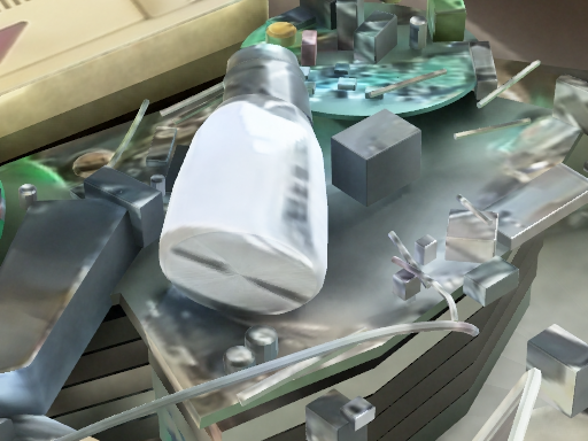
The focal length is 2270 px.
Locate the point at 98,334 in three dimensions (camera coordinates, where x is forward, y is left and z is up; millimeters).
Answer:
(619, 53, -31)

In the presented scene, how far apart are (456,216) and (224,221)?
0.226ft

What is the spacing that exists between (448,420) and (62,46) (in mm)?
156

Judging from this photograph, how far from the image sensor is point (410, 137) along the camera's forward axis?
2.010 feet

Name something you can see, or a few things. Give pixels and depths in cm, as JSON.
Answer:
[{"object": "dark rectangular block", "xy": [49, 258], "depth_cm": 59.9}]

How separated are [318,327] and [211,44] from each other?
0.118 m

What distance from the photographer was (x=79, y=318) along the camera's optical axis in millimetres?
593

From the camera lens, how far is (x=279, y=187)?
577mm

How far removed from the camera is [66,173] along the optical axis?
2.124ft

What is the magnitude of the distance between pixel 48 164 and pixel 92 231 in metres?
0.054

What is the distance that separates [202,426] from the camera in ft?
1.892

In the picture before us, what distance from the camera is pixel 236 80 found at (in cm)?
61.0

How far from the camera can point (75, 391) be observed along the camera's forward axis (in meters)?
0.633

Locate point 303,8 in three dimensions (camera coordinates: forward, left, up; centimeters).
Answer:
(67.4, -0.3, 6.3)

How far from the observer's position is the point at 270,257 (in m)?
0.575

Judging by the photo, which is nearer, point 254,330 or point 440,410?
point 254,330

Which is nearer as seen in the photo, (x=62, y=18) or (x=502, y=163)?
(x=502, y=163)
